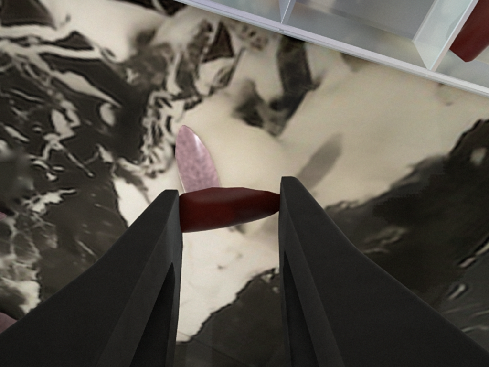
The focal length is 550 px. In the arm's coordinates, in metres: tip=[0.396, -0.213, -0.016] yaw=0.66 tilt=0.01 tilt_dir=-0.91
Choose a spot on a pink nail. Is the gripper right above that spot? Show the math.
Pink nail: at (196, 155)
Spot straight below the gripper: (232, 112)
Error right in the picture: about -0.011 m
Error up in the picture: about -0.012 m
Picture right, in the arm's axes = (cos(yaw), sin(yaw)) = (cos(0.66), sin(0.66)) = (0.790, 0.613)
Picture up, in the arm's axes = (-sin(yaw), cos(yaw)) = (-0.613, 0.790)
Move = error right * picture right + error up * picture up = -0.011 * (0.790, 0.613) + (-0.012) * (-0.613, 0.790) = (-0.001, -0.016) m
Goal = tip + move = (0.396, -0.213) + (-0.001, -0.016) = (0.395, -0.229) m
Distance to move = sqrt((-0.001)^2 + (-0.016)^2) = 0.016 m
Lined up (within 0.02 m)? 0.016 < 0.02, so yes
